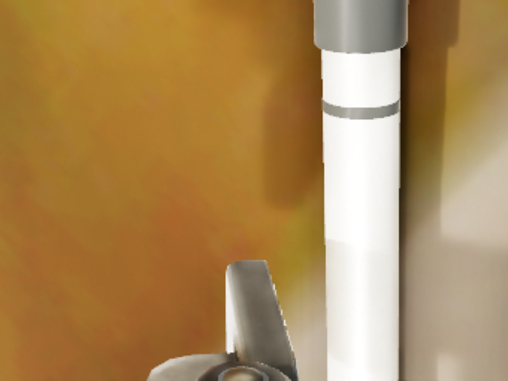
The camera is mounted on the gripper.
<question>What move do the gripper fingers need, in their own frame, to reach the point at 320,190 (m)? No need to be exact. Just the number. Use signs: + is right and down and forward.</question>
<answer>[-0.01, -0.01, +0.02]</answer>
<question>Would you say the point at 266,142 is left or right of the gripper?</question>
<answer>left</answer>
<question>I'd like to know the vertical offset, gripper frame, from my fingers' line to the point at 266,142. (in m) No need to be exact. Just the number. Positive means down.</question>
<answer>-0.02</answer>
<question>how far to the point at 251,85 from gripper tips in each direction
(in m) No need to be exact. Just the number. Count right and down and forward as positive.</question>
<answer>[-0.02, -0.03, +0.02]</answer>
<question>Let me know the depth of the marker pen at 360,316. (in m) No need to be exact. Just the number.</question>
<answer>0.17</answer>
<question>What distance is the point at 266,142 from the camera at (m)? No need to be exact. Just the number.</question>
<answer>0.18</answer>
